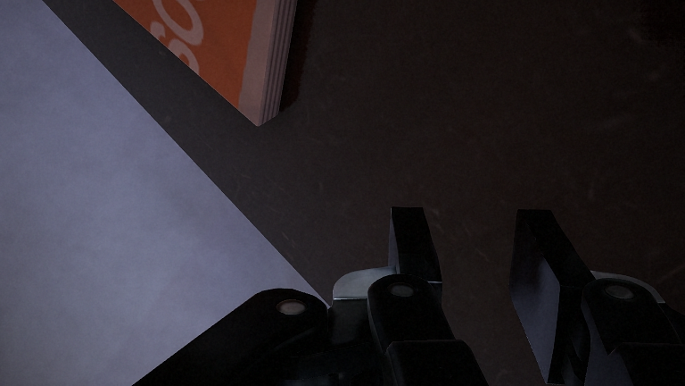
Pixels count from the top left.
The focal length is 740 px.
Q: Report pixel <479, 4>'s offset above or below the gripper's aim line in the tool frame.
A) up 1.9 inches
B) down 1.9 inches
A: A
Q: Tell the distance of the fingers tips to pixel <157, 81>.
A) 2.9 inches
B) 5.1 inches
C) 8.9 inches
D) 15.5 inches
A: C
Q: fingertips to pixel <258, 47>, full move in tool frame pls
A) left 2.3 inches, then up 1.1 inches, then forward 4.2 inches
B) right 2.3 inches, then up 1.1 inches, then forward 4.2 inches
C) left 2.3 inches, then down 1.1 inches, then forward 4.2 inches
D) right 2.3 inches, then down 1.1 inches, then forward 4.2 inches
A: A
